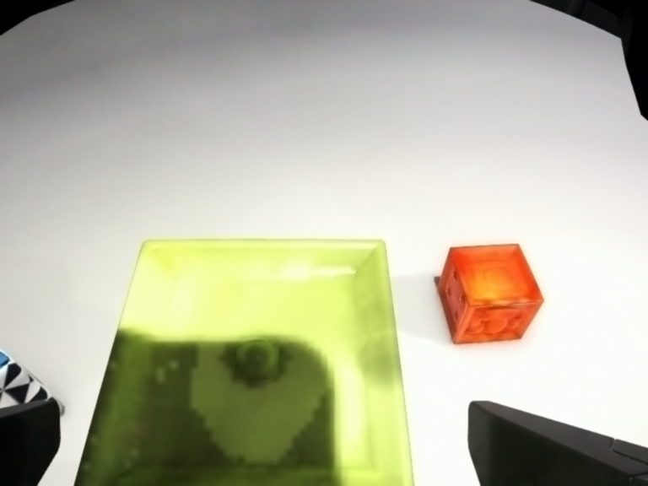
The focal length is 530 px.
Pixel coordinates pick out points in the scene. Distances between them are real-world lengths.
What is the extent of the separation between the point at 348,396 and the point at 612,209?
48.5cm

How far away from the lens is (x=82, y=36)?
703 mm

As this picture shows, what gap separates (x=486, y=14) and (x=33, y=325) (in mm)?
682

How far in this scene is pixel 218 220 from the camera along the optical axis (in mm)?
486

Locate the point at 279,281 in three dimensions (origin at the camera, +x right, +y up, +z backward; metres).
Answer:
(-0.009, -0.008, -0.111)

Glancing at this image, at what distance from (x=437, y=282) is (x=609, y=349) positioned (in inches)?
5.36

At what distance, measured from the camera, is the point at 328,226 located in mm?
481

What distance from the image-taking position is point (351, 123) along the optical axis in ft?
1.91

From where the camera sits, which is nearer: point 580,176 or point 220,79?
point 580,176

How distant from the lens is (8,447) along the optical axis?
94 mm

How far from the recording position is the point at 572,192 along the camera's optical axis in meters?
0.51

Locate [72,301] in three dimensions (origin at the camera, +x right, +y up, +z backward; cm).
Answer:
(-20.2, -4.7, -42.7)

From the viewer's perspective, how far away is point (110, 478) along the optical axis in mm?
84

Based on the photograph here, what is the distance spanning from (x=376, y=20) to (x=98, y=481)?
74.4 centimetres

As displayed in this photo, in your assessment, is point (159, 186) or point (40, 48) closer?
point (159, 186)

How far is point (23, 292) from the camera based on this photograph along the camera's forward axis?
1.420 ft

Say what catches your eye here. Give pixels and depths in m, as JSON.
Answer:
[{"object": "orange block", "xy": [472, 298], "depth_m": 0.366}]

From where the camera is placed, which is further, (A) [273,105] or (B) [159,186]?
(A) [273,105]
